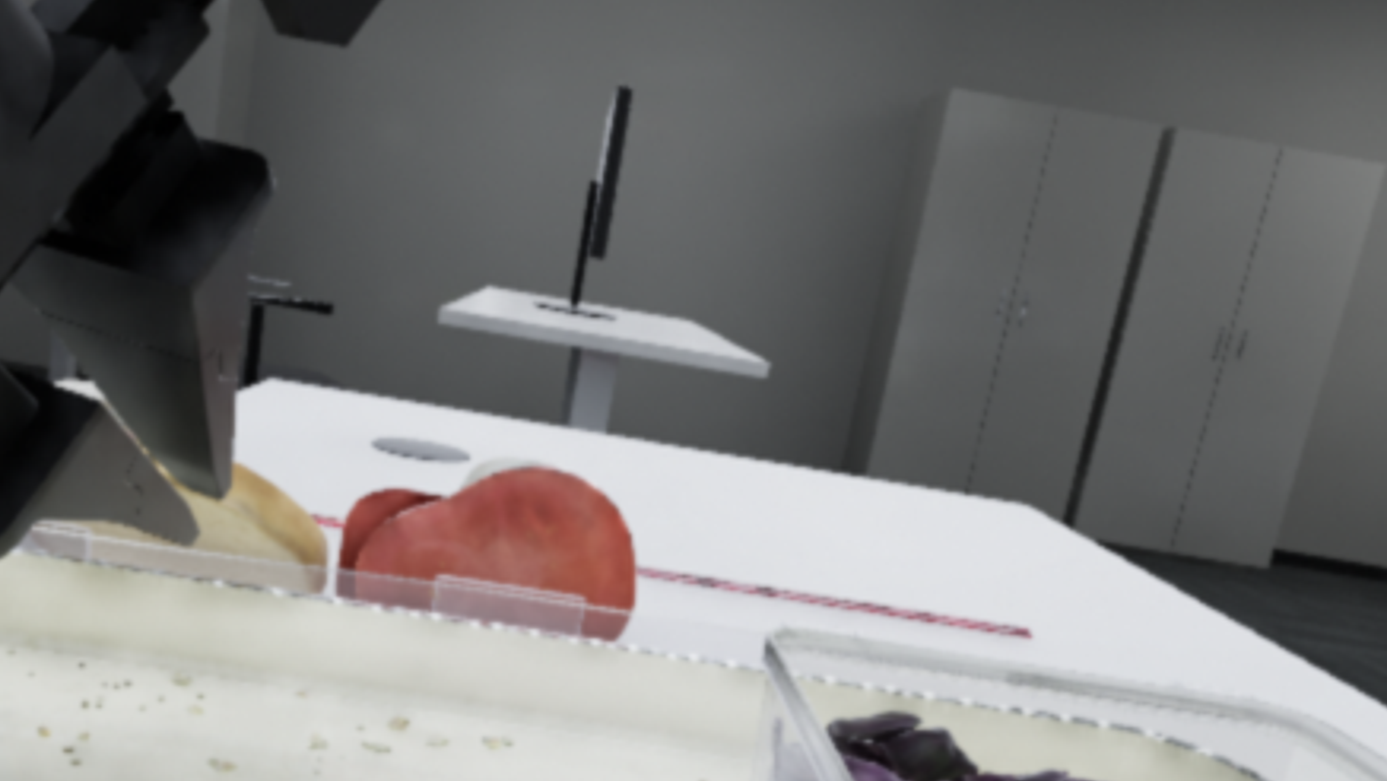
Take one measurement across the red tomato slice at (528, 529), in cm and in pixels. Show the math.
True size ≈ 6.9 cm
Opposite edges: (400, 511), (634, 545)
Size in the image = √((634 - 400)² + (545 - 511)²) = 236 px
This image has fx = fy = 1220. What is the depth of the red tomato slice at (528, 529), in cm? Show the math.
Distance = focal length · true size / size in the image = 1220 · 6.9 / 236 = 35.7 cm
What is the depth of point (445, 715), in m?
0.333
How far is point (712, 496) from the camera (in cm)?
75.1
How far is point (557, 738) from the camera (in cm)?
33.1
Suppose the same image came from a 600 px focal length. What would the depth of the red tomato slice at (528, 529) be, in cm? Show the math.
Distance = focal length · true size / size in the image = 600 · 6.9 / 236 = 17.5 cm
